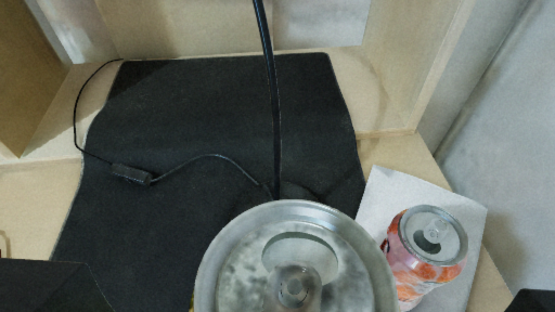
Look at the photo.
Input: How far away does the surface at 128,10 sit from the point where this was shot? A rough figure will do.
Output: The range from the camera to the surface at 128,10 is 53 cm.
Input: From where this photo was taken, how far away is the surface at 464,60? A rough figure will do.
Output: Relative to the camera, the surface at 464,60 sits at a depth of 74 cm.
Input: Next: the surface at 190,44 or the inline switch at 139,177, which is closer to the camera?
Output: Of the surface at 190,44 and the inline switch at 139,177, the lower depth value goes to the inline switch at 139,177.
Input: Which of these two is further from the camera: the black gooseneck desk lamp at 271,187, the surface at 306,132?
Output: Comparing the black gooseneck desk lamp at 271,187 with the surface at 306,132, the object at greater depth is the surface at 306,132.
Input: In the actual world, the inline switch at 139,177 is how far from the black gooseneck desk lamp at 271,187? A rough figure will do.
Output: Taking depth into account, the inline switch at 139,177 and the black gooseneck desk lamp at 271,187 are 18 cm apart.
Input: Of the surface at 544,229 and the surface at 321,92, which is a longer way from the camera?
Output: Depth comparison of the surface at 544,229 and the surface at 321,92: the farther is the surface at 544,229.
